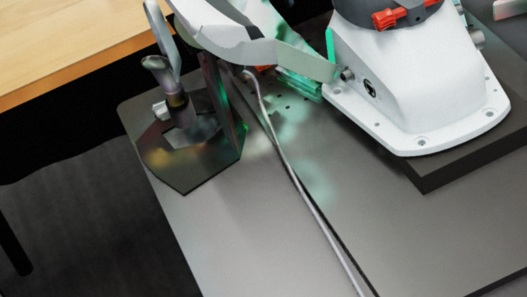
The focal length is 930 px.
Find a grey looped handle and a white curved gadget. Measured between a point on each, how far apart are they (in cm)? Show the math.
Grey looped handle: pixel (162, 70), depth ≈ 112.1 cm
White curved gadget: pixel (223, 25), depth ≈ 97.5 cm
Offset across the image ≈ 8.0 cm
Depth offset = 112.1 - 97.5 = 14.6 cm
Straight-line distance = sqrt(offset across the image^2 + depth offset^2) = sqrt(8.0^2 + 14.6^2) = 16.6 cm
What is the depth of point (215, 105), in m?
1.123
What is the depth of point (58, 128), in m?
2.415
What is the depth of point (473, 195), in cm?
96.3
